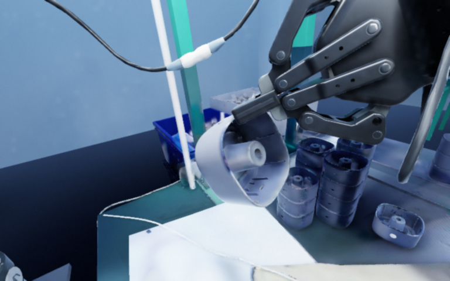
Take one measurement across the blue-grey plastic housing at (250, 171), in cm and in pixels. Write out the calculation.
True size ≈ 8.1 cm
Edge pixels: (223, 121), (269, 204)
Size in the image = sqrt((269 - 223)^2 + (204 - 121)^2) = 95 px
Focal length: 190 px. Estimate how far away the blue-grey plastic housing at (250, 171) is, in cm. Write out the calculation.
Distance from the camera = focal length * true size / size in the image = 190 * 8.1 / 95 = 16.2 cm
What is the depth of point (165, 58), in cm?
45.5
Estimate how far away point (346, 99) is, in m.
0.135
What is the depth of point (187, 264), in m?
0.405
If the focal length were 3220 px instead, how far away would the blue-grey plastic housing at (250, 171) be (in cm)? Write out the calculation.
Distance from the camera = focal length * true size / size in the image = 3220 * 8.1 / 95 = 274.5 cm
